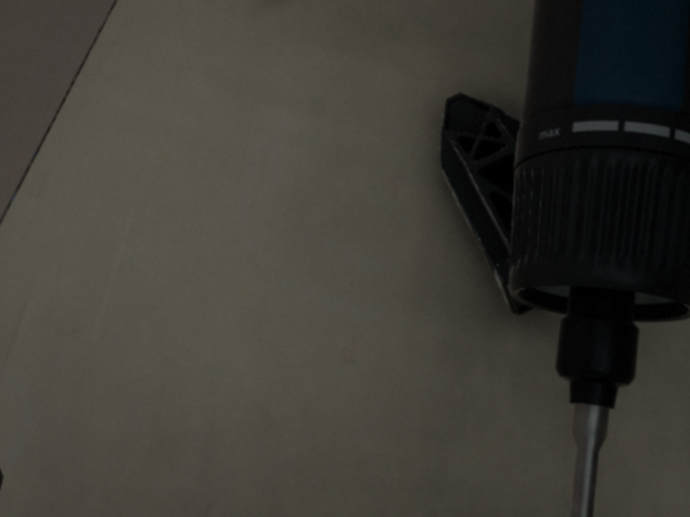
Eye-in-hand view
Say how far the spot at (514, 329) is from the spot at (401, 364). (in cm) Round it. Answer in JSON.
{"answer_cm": 4}
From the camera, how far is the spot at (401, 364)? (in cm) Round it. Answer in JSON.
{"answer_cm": 26}
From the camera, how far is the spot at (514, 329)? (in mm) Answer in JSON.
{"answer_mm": 244}
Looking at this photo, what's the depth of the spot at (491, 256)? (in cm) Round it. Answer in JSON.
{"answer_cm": 24}
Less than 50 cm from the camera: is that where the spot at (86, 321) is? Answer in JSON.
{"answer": true}
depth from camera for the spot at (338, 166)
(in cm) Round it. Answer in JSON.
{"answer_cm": 30}
